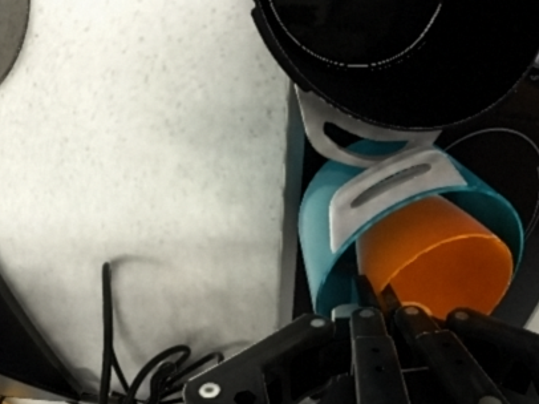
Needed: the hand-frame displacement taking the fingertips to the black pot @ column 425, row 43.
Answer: Head 1.4 inches right, 5.0 inches up and 1.3 inches forward.
